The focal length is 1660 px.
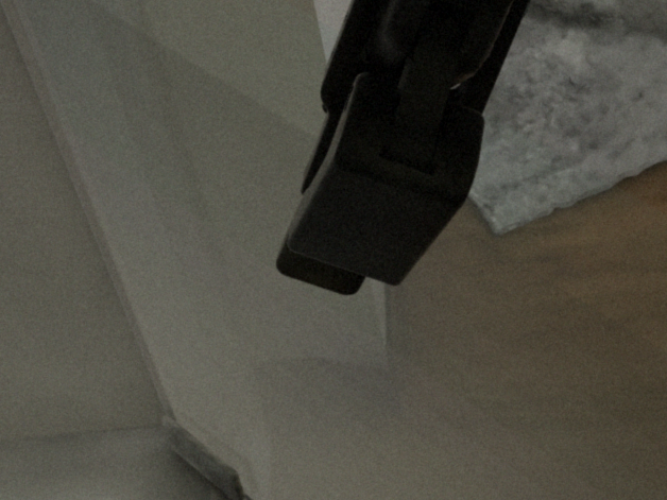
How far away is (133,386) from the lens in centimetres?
172.9

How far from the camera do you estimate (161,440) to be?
177.5 cm

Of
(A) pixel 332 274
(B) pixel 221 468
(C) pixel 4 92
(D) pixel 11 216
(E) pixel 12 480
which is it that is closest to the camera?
(A) pixel 332 274

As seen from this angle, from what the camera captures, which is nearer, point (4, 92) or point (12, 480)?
point (4, 92)

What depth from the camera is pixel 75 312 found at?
1628 millimetres

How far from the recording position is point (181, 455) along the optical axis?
173.2 cm

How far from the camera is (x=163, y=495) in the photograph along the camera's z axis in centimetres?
173.1

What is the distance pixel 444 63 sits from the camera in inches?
13.05

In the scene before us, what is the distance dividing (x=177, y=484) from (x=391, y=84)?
144.3cm

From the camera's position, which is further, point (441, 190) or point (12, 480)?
point (12, 480)

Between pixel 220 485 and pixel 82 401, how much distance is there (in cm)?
17.9

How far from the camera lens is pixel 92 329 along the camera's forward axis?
1650 mm

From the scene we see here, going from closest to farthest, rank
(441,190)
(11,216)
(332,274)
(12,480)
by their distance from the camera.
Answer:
(441,190) → (332,274) → (11,216) → (12,480)

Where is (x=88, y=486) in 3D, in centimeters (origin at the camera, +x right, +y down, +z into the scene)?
(-25.8, 25.0, 175.1)

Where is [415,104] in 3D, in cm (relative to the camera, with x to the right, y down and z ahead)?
(1.6, -2.9, 32.7)

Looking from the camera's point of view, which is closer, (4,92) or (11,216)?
(4,92)

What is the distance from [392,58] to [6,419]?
58.84 inches

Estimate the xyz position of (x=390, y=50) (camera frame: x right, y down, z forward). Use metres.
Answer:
(0.012, -0.041, 0.338)

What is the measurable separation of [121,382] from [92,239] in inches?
9.26

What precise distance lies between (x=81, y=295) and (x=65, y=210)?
127 millimetres

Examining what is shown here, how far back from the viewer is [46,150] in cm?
144.4

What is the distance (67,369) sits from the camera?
1.704m

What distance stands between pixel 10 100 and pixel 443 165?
1.118 meters
